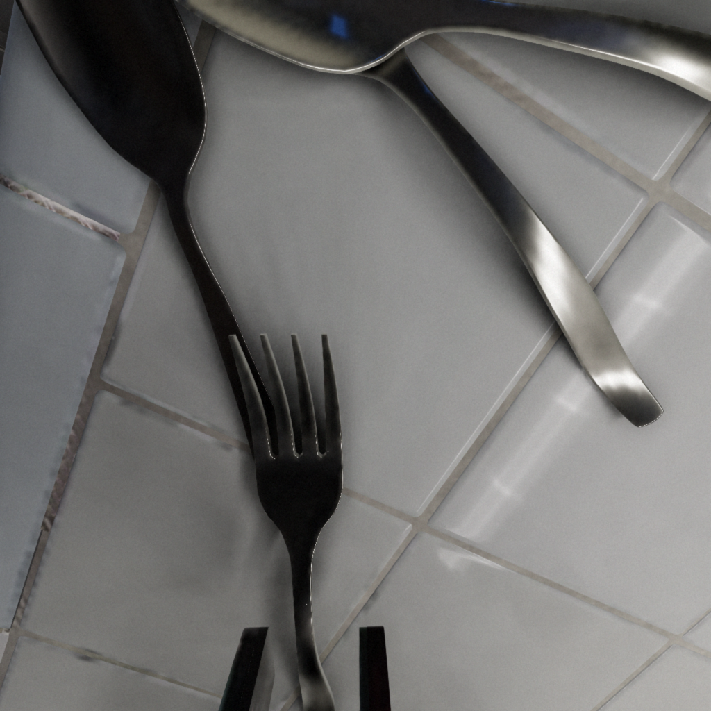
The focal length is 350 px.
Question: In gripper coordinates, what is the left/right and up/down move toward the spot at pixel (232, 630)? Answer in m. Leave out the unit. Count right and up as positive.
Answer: (-0.034, -0.025)

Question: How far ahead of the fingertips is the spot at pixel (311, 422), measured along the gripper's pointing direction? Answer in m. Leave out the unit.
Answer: 0.014

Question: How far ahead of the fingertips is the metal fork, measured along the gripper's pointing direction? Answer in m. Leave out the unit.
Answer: 0.015

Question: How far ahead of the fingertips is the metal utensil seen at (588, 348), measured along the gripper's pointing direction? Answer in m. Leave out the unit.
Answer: 0.017

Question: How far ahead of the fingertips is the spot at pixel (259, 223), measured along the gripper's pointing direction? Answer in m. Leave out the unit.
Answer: 0.022

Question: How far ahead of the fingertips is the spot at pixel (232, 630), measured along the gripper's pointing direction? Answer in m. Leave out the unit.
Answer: 0.022

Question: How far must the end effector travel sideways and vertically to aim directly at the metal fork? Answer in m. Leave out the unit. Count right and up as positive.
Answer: (-0.009, 0.040)

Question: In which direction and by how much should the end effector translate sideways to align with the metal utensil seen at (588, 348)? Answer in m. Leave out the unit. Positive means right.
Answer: 0.071

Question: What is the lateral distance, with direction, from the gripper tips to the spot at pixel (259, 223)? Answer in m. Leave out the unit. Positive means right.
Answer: -0.012

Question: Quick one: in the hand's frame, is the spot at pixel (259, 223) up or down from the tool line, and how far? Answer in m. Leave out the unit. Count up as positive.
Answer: 0.114

